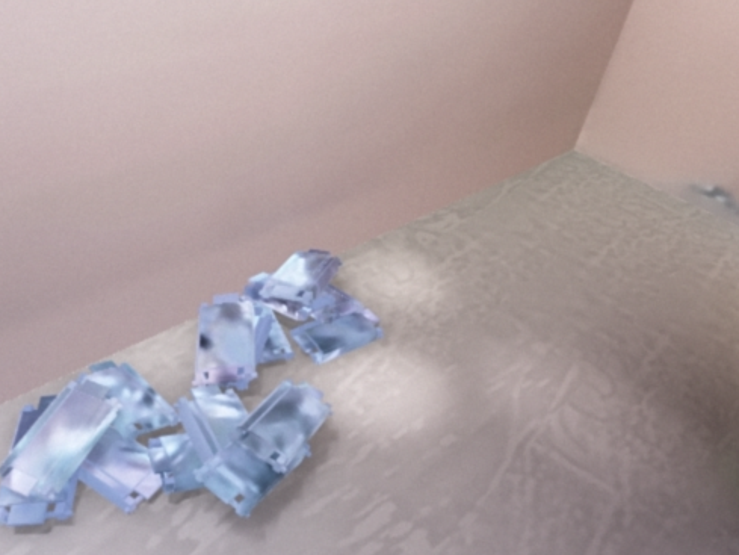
The estimated depth of the point at (200, 386) from the camera is 31.8 cm.
Along the camera's viewing axis, the point at (354, 313) is 38.4 cm out.
The range from the camera to the point at (109, 440) is 28.7 cm.
The point at (324, 342) lies at roughly 36.1 cm from the camera.
The point at (321, 395) is at a depth of 30.5 cm.
The depth at the point at (144, 496) is 27.1 cm.
The estimated depth of the point at (163, 466) from the camera is 27.3 cm.
